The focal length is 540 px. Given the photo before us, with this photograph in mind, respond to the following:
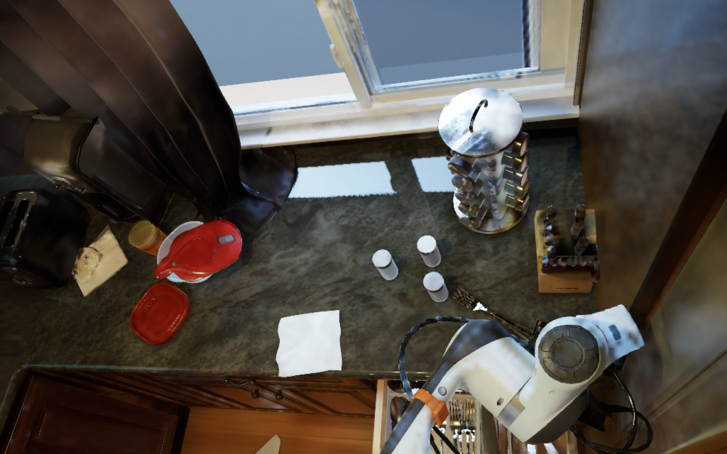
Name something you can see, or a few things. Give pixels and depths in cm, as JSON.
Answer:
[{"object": "white paper napkin", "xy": [309, 350], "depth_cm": 128.3}, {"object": "red lid", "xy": [165, 310], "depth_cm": 144.2}, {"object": "knife block", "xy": [565, 259], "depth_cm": 98.6}]

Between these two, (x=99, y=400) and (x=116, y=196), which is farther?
(x=99, y=400)

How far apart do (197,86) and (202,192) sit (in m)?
0.375

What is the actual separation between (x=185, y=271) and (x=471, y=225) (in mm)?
718

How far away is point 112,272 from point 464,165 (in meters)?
1.083

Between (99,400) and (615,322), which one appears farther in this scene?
(99,400)

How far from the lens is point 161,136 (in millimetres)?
1387

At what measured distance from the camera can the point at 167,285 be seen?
146.3 centimetres

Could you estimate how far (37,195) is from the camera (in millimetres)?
1516

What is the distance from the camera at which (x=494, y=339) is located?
2.358 feet

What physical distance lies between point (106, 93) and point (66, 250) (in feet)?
1.882

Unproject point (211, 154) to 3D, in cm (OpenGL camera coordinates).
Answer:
(-40.5, 19.3, -143.8)

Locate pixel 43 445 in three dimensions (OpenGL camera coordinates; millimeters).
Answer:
(-937, -640, -1577)

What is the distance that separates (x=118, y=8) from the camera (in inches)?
41.69

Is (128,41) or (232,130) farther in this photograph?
(232,130)

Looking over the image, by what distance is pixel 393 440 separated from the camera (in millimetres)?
651

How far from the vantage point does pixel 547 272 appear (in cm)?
109.5

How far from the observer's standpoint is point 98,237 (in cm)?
162.3
